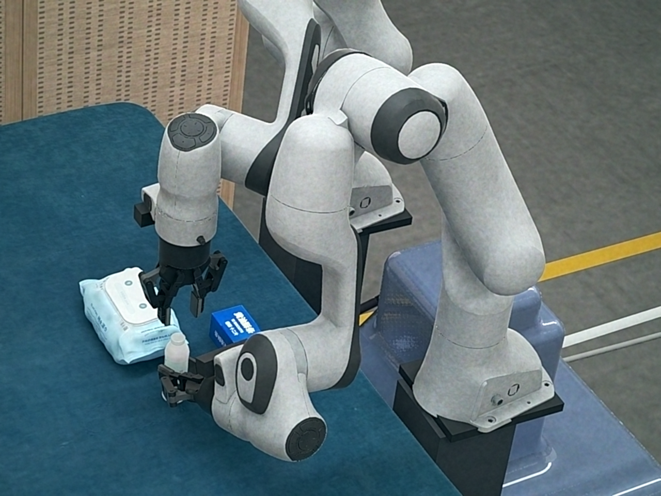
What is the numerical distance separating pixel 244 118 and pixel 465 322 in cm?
45.4

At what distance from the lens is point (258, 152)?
9.088 ft

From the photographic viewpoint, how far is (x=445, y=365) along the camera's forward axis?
9.813 feet

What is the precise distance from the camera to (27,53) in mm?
3831

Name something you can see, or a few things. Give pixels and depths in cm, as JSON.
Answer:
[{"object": "white small bottle", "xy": [175, 360], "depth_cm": 295.6}]

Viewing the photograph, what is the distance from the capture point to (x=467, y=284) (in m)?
2.918

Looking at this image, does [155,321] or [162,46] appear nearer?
[155,321]

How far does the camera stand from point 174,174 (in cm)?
272.6

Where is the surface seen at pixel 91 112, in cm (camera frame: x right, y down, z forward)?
(-43.5, -24.5, 358.9)

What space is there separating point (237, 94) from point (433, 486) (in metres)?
1.428

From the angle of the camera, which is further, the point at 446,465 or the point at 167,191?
the point at 446,465

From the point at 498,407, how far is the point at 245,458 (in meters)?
0.407

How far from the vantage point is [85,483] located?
2.862 meters

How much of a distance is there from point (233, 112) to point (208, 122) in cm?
9.1

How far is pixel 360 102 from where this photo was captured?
2.595m

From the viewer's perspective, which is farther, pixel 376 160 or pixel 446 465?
pixel 376 160

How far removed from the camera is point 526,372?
9.977 feet

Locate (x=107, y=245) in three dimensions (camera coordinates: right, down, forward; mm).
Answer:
(-372, -4, 3295)
